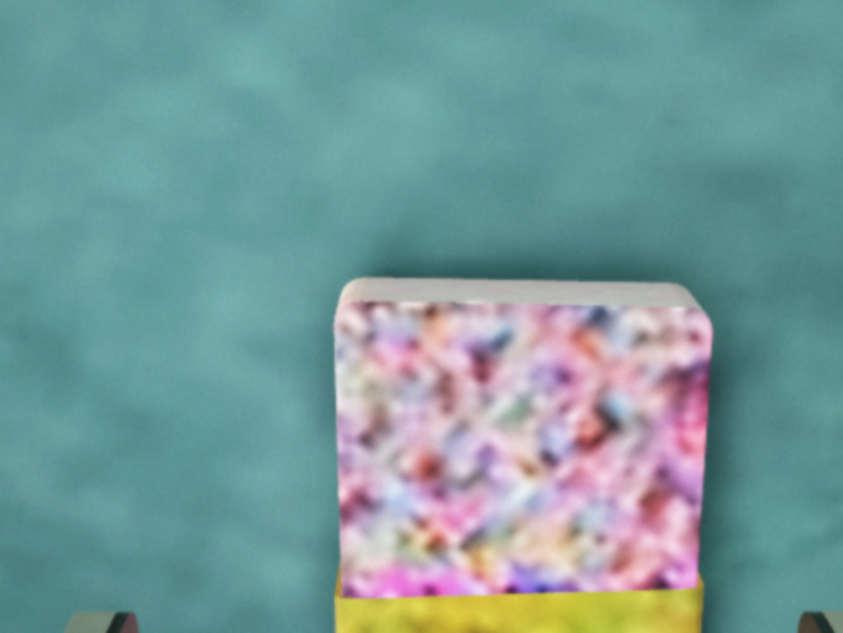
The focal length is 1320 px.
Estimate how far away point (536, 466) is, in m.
0.204
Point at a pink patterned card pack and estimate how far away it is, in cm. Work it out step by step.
Location: (555, 529)
Endpoints: (339, 507), (700, 507)
Size in pixels = 700 - 339 = 361 px
Physical size: about 5.6 cm
Distance from the camera = focal length * physical size / size in pixels = 1320 * 5.6 / 361 = 20.5 cm
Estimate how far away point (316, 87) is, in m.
0.202
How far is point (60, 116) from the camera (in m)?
0.203
